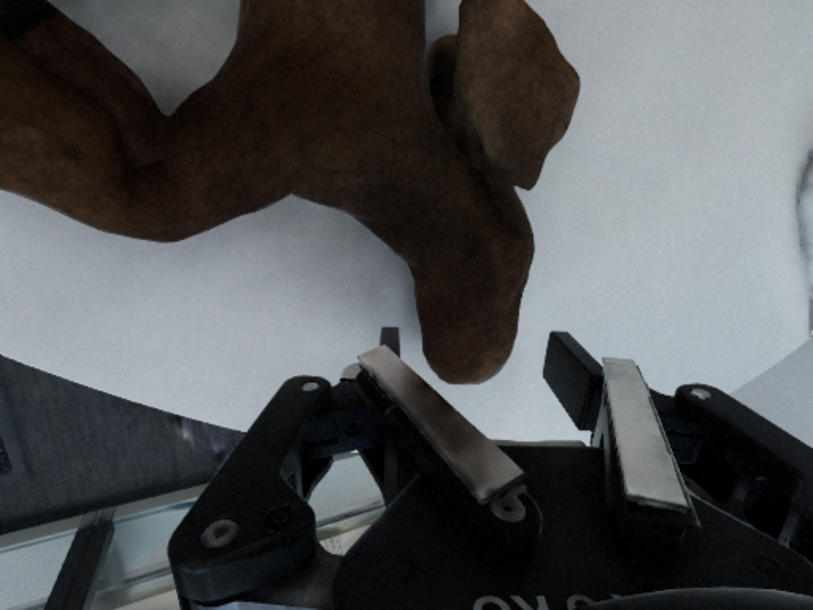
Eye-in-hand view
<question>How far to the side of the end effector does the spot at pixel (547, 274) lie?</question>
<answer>Right: 1.8 inches.</answer>
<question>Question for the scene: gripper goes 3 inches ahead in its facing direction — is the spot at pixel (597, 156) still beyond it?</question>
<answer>No.</answer>
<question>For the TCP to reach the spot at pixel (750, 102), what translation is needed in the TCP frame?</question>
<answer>Right: 6.9 inches, up: 4.1 inches, forward: 3.8 inches.</answer>
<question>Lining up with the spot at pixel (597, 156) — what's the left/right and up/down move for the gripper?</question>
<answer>Right: 2.7 inches, up: 3.0 inches.</answer>
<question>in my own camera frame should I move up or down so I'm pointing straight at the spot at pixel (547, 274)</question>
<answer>Up.</answer>
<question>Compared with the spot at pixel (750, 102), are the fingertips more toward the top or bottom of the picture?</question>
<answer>Bottom.</answer>
